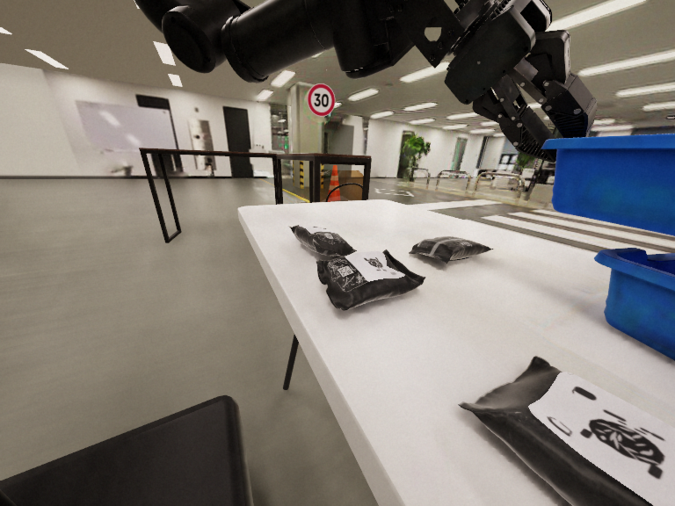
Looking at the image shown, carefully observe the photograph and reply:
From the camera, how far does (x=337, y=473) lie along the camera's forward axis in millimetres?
712

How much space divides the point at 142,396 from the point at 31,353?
0.70 m

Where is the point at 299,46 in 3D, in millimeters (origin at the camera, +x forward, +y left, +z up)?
(318, 54, 290)

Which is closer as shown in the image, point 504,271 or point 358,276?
point 358,276

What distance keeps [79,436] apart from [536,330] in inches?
52.62

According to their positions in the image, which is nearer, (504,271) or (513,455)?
(513,455)

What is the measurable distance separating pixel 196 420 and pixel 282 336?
678 mm

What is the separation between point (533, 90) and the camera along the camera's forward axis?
238mm

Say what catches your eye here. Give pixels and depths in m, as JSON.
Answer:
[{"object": "black packet", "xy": [368, 279], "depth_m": 0.254}, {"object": "blue tray", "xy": [627, 167], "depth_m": 0.202}]

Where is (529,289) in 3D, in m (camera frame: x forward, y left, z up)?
(0.322, -0.274, -0.052)

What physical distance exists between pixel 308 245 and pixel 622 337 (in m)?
0.40

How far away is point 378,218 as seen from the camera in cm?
68.2

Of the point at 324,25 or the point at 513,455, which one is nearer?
the point at 513,455

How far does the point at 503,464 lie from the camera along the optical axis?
0.432ft

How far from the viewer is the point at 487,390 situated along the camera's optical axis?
0.17 metres

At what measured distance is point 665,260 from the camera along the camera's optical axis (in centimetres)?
25.6

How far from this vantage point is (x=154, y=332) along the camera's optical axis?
4.035ft

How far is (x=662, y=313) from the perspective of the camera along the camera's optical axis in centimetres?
20.8
